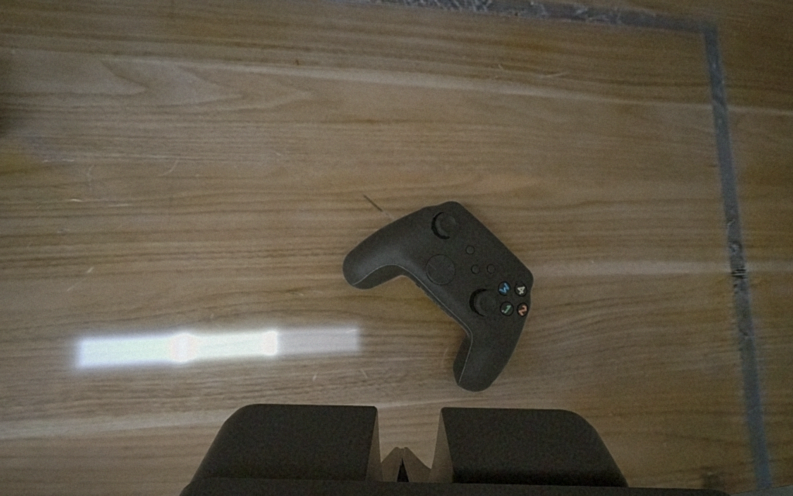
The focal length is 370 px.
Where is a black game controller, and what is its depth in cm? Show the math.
Position in the image: (487, 297)
Edge pixels: (385, 225), (516, 347)
Apparent size = sqrt((516 - 385)^2 + (347 - 225)^2) = 179 px
True size: about 13.9 cm
Depth = focal length * true size / apparent size = 370 * 13.9 / 179 = 28.7 cm
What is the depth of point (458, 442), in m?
0.044
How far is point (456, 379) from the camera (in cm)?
29.4
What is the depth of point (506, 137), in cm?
34.7
